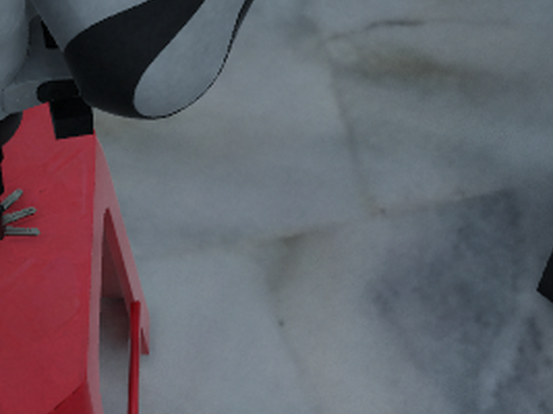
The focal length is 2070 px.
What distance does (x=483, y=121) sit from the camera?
6.888 ft

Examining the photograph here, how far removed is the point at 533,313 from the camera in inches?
78.79

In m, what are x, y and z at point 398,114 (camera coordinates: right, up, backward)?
(0.123, 0.093, -2.096)

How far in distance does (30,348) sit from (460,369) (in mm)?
615

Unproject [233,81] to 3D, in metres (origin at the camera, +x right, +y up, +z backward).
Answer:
(-0.044, 0.127, -2.101)

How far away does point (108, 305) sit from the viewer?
1.97 meters

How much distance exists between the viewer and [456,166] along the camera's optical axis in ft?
6.80

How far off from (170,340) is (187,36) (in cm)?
80.9

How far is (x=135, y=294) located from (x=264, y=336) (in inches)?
7.33

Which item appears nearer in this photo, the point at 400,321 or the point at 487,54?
the point at 400,321

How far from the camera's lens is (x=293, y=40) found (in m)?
2.13

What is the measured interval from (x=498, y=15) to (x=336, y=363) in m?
0.43

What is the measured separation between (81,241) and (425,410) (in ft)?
1.79

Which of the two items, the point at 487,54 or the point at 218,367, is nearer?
the point at 218,367

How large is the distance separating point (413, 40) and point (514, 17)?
111 millimetres

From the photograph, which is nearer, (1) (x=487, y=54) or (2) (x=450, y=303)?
(2) (x=450, y=303)

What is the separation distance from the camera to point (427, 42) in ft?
7.02

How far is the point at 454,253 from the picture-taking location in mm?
2026

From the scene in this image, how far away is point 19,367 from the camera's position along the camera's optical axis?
1457 millimetres

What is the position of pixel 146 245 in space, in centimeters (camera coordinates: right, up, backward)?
(-12.7, -3.7, -200.7)

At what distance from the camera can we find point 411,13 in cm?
215.5
